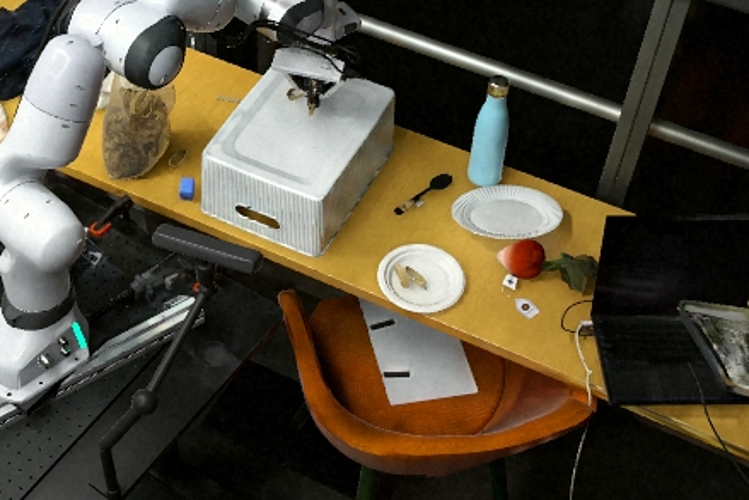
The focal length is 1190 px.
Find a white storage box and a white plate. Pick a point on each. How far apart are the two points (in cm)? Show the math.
White storage box: pixel (307, 154), depth ≈ 235.4 cm
White plate: pixel (531, 205), depth ≈ 247.7 cm
Difference in the image plane ≈ 47.4 cm
Depth difference = 247.7 − 235.4 = 12.3 cm
Straight-line distance = √(difference in the image plane² + depth difference²) = √(47.4² + 12.3²) = 49.0 cm
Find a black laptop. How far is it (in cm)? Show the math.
Pixel: (633, 328)
Opposite edges: (673, 215), (676, 405)
Size in the image = √((676 − 673)² + (405 − 215)²) = 190 px
True size ≈ 35.3 cm
Depth = focal length × true size ÷ size in the image = 1190 × 35.3 ÷ 190 = 221.1 cm
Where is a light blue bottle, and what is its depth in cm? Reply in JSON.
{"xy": [488, 174], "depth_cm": 249.0}
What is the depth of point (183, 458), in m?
2.938
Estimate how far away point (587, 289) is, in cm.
235.7
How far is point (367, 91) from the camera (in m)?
2.471
